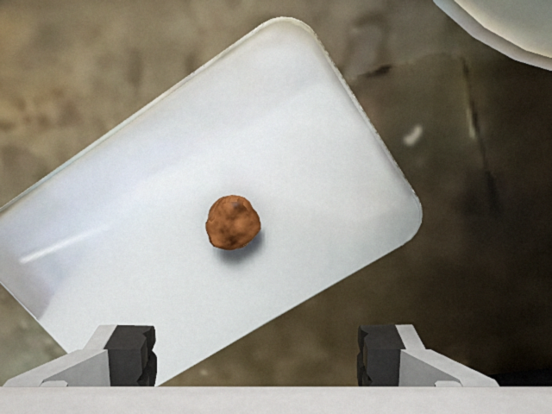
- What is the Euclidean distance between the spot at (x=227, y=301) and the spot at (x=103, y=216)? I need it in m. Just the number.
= 0.075
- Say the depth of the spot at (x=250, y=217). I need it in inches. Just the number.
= 10.6
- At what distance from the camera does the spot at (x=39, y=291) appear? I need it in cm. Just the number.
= 29.9
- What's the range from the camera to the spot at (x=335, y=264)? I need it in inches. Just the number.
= 11.5
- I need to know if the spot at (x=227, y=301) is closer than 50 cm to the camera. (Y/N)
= Y
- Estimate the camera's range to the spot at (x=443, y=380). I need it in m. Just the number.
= 0.134
